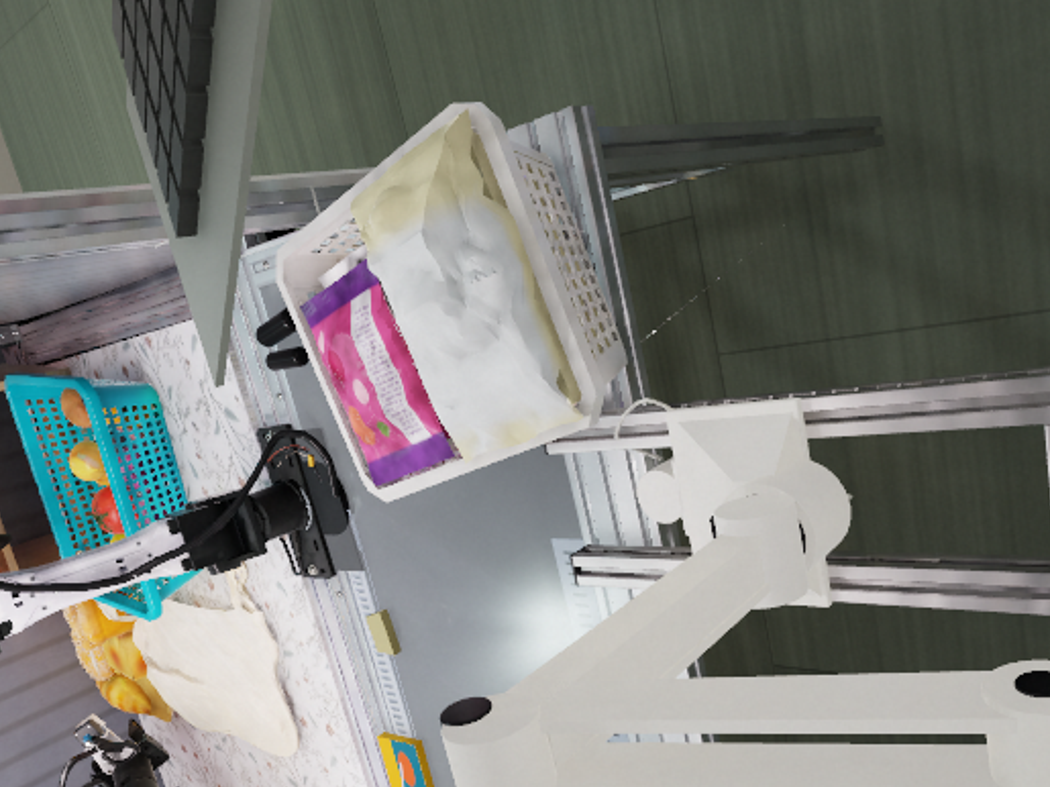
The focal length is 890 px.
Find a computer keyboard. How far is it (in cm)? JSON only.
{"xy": [170, 5], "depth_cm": 41.7}
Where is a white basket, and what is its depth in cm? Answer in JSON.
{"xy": [508, 174], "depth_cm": 63.0}
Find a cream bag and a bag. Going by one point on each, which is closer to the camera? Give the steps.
Cream bag: pixel (227, 692), depth: about 136.0 cm
Bag: pixel (476, 268), depth: about 62.0 cm
Depths: 62.0 < 136.0
Answer: bag
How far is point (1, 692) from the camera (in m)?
1.57
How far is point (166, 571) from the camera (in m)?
1.00
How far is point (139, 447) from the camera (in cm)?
121.3
